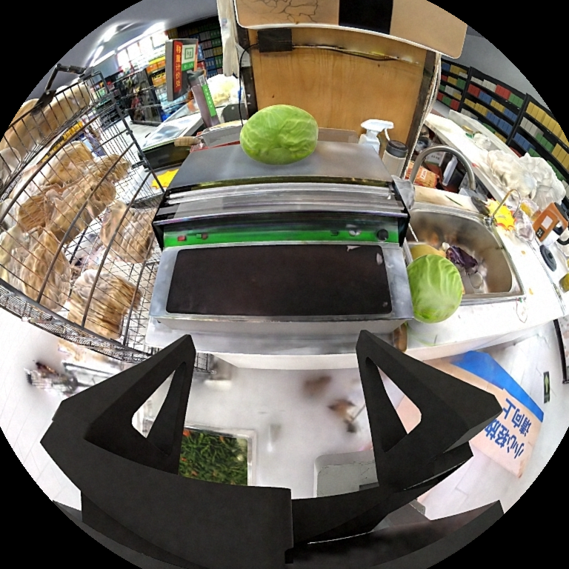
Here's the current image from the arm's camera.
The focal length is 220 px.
If I'm looking through this camera, how far away is the green cabbage at x=263, y=139? Reply in plain English.
=> That's 33.4 cm.
Estimate depth: the metal wire basket at x=58, y=321. Reply in plain English.
=> The metal wire basket at x=58, y=321 sits about 30.3 cm away.
What's the straight distance from point x=176, y=258 over to the green cabbage at x=263, y=139? Reply in plain English.
=> Around 27.8 cm.
What is the distance between the camera and the steel tap at x=470, y=175? Reply in plain English.
=> About 34.2 cm.
Which has the lower depth value, point x=176, y=258 or point x=390, y=408? Reply in plain English.
=> Going with point x=390, y=408.
What's the depth to the film wrap dispenser at x=318, y=238? Reply in plain English.
=> Maybe 39.0 cm.
Range to point x=433, y=269? Reply in plain English.
=> Roughly 33.1 cm from the viewpoint.
